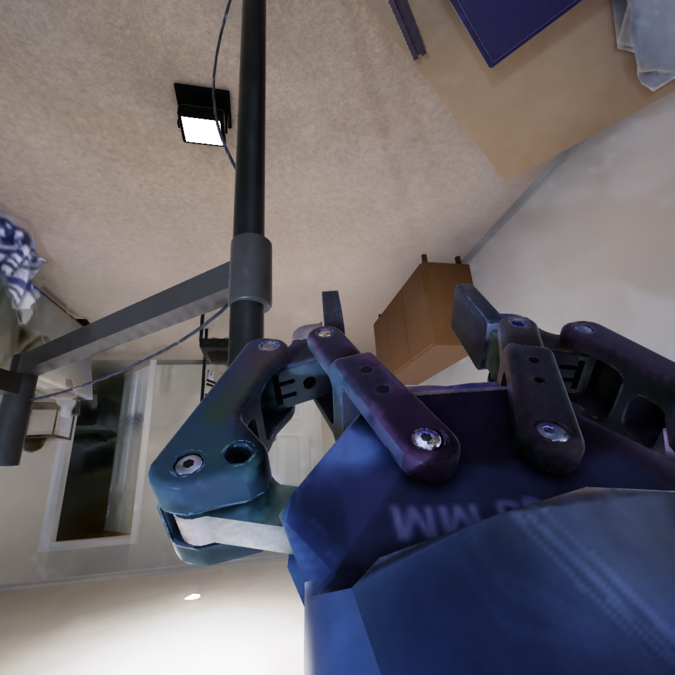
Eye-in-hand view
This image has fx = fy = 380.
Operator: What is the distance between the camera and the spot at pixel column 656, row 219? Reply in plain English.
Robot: Relative to the camera, the spot at pixel column 656, row 219 sits at a depth of 152.5 cm.
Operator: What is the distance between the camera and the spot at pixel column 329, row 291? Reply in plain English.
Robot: Relative to the camera, the spot at pixel column 329, row 291 sits at a depth of 16.1 cm.
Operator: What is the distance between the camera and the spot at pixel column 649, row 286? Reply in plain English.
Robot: Relative to the camera, the spot at pixel column 649, row 286 sits at a depth of 155.0 cm.
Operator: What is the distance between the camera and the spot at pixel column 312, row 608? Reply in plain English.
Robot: Relative to the camera, the spot at pixel column 312, row 608 sits at a depth of 5.7 cm.
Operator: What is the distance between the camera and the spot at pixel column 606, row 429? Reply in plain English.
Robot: Relative to the camera, the spot at pixel column 606, row 429 sits at a depth of 8.5 cm.
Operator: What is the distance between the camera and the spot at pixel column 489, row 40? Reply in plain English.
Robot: Relative to the camera, the spot at pixel column 489, row 40 sits at a depth of 58.9 cm.
